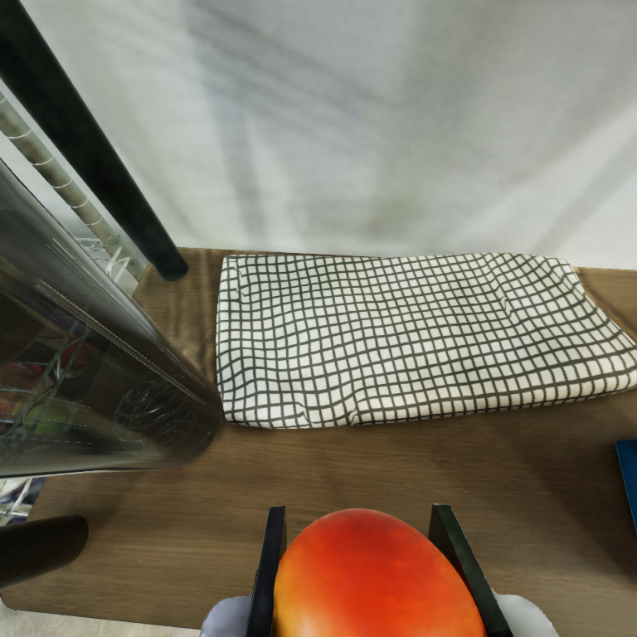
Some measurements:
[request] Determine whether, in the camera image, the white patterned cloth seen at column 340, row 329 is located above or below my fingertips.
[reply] above
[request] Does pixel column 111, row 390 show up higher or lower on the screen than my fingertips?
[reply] higher
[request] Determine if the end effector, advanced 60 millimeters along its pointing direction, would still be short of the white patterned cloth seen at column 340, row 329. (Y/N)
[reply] Y
